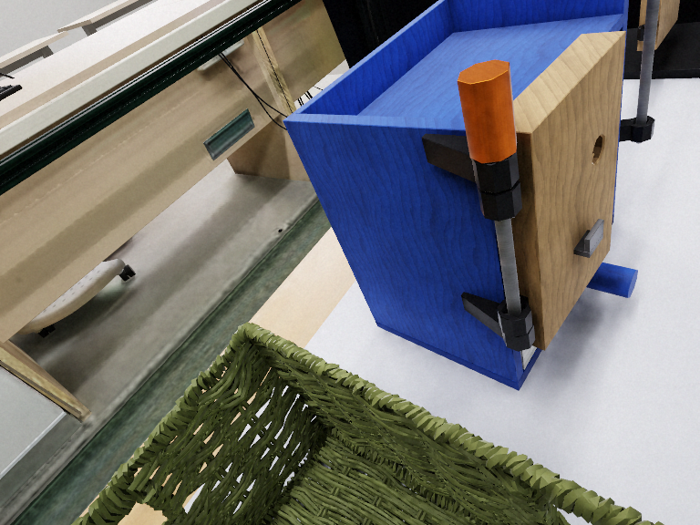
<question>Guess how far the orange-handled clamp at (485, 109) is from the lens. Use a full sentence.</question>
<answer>The camera is separated from the orange-handled clamp at (485, 109) by 13.4cm.</answer>
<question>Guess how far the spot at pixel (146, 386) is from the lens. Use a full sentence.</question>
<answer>The camera is separated from the spot at pixel (146, 386) by 129.0cm.</answer>
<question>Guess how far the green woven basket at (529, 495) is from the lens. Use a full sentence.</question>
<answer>The camera is separated from the green woven basket at (529, 495) by 13.8cm.</answer>
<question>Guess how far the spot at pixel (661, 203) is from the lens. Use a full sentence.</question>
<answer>The camera is separated from the spot at pixel (661, 203) by 34.6cm.</answer>
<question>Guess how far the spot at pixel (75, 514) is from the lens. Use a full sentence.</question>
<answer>The camera is separated from the spot at pixel (75, 514) by 105.6cm.</answer>
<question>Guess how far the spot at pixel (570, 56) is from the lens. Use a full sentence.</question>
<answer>The camera is separated from the spot at pixel (570, 56) by 18.2cm.</answer>
